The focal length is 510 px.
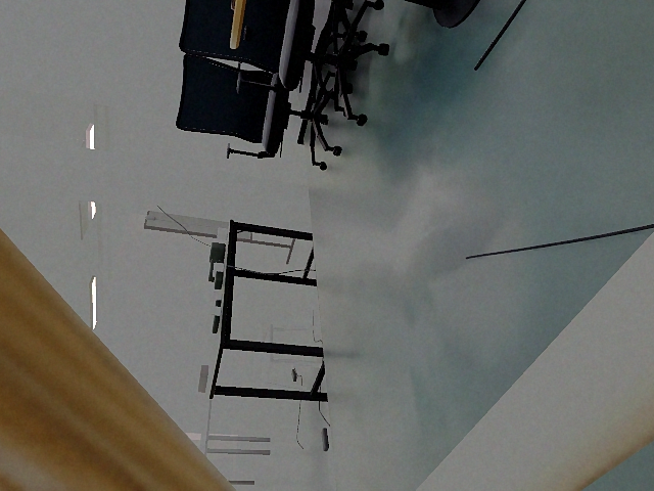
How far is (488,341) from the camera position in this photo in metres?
1.311

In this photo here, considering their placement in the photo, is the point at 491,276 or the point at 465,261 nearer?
the point at 491,276

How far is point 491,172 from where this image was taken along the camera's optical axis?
141.4 cm

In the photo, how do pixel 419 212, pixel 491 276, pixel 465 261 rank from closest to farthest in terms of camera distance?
1. pixel 491 276
2. pixel 465 261
3. pixel 419 212

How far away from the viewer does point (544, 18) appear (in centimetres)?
126.5

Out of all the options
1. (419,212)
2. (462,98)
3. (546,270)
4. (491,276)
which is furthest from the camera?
(419,212)

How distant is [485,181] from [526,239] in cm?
28.0

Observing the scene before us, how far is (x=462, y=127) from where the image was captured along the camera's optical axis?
1.622 metres

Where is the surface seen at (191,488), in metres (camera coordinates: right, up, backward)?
(-0.013, -0.023, -0.049)

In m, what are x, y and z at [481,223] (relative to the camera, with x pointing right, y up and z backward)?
(0.435, 0.062, -1.425)

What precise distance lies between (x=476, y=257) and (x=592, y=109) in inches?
19.78

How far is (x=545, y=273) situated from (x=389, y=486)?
106.0cm

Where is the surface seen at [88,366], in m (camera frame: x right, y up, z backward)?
(-0.017, -0.009, -0.037)

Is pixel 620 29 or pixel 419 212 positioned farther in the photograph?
pixel 419 212

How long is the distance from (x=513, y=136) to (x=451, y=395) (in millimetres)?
739

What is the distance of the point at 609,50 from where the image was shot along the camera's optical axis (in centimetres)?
102.6

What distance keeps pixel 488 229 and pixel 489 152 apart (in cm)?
22.4

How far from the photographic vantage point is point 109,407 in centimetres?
3.9

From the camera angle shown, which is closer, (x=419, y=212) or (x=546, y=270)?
(x=546, y=270)

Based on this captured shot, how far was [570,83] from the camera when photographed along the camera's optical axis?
1.131 meters

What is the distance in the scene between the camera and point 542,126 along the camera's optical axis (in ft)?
3.980

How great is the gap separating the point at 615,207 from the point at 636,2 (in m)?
0.400

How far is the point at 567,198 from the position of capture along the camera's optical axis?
109.0 cm
